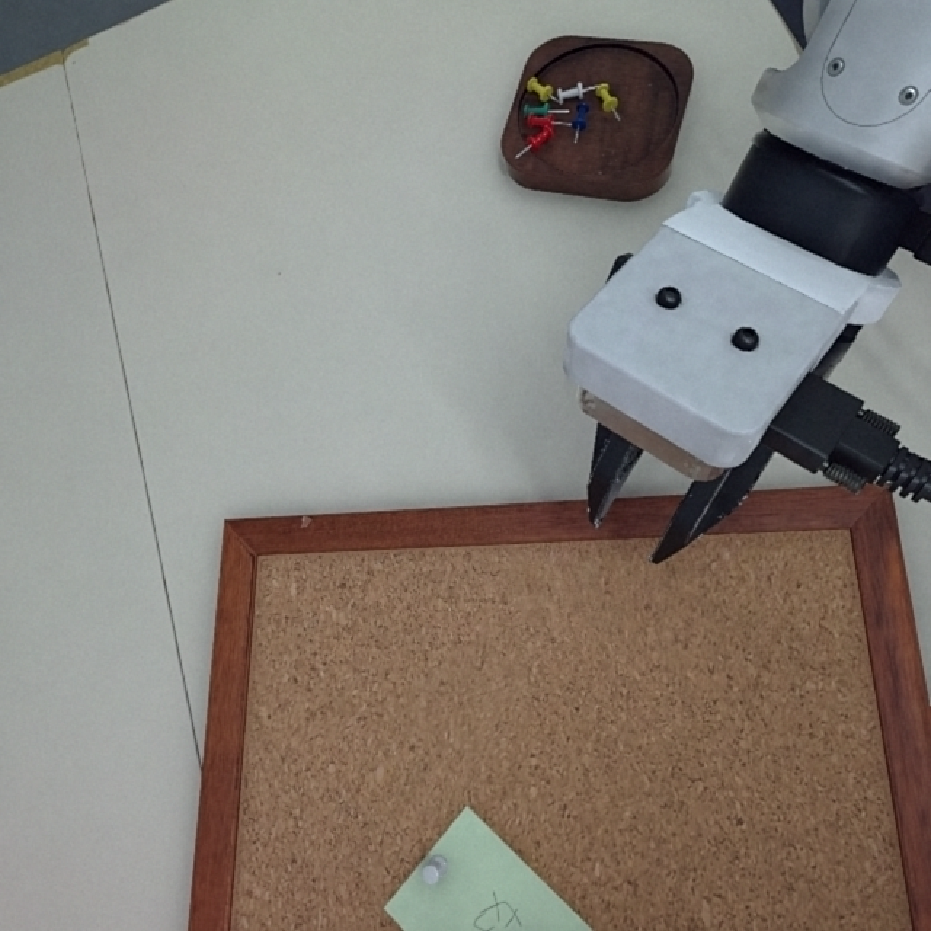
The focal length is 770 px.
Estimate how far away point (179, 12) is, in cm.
50.3
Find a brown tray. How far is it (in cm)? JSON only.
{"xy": [653, 114], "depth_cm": 39.8}
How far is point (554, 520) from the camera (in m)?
0.340
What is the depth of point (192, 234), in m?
0.447
